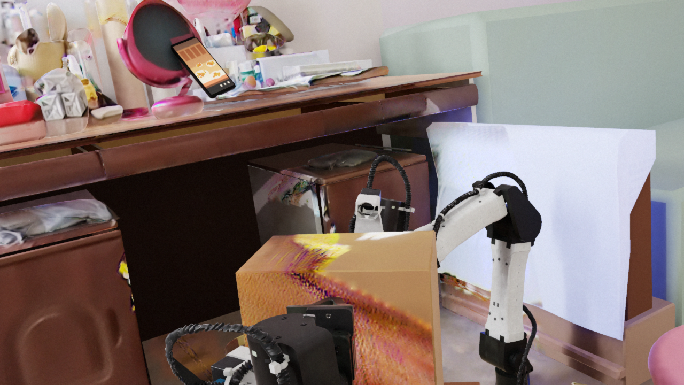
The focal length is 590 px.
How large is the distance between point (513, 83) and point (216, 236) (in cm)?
97.4

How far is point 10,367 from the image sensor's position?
1126 millimetres

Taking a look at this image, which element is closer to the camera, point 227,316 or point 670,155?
point 670,155

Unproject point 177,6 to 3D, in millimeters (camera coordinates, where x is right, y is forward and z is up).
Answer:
(-467, 1677, 526)

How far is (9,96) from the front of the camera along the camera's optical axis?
1.231 metres

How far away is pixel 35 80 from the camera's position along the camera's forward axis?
4.531 ft

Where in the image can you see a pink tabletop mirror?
(154, 21)

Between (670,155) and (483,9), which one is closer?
(670,155)

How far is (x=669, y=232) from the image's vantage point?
121.3cm

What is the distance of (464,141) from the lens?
4.657 feet

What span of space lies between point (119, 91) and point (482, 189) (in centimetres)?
98.8

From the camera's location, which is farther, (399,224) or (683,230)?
(683,230)

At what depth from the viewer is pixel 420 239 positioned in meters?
0.736

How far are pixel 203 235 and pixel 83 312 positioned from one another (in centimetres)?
62.9

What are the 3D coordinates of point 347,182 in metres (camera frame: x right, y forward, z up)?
(0.013, 1.421, 0.025)

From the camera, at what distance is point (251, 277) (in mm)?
676

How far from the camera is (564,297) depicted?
4.098 ft

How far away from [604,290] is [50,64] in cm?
132.6

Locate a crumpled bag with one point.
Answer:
[79,214]
